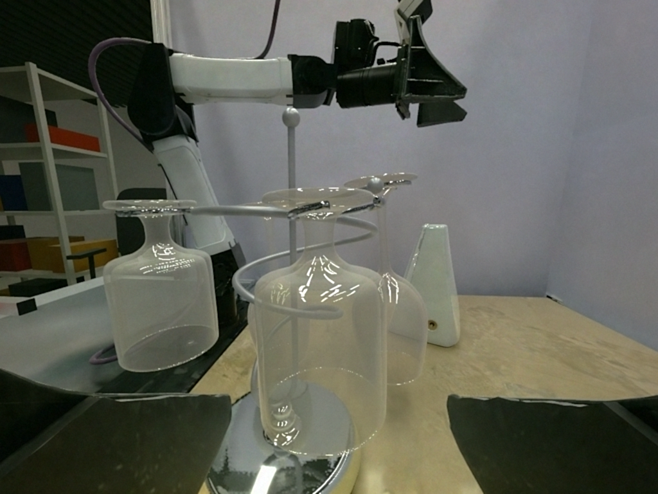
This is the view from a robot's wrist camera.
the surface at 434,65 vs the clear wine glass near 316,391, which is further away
surface at 434,65
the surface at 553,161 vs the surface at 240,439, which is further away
surface at 553,161
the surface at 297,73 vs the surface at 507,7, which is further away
surface at 507,7
